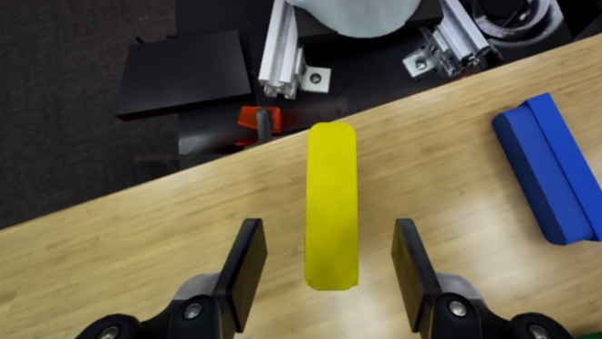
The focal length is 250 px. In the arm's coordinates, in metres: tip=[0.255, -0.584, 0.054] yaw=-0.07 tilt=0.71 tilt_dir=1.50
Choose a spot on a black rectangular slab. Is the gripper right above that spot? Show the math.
Black rectangular slab: at (159, 79)
Going straight down, the gripper lands at: (330, 230)
Error right in the picture ≈ -0.230 m
Error up in the picture ≈ 0.194 m
Picture right, in the arm's axes = (cos(yaw), sin(yaw)) = (cos(-0.07), sin(-0.07)) = (0.998, -0.070)
Picture up, in the arm's axes = (-sin(yaw), cos(yaw)) = (0.070, 0.998)
Move = error right * picture right + error up * picture up = -0.230 * (0.998, -0.070) + 0.194 * (0.070, 0.998) = (-0.216, 0.210) m
New position = tip + move = (0.255, -0.584) + (-0.216, 0.210) = (0.039, -0.374) m
Distance to move = sqrt((-0.216)^2 + 0.210^2) = 0.301 m
Lined up (within 0.02 m)? 0.301 >= 0.02, so no
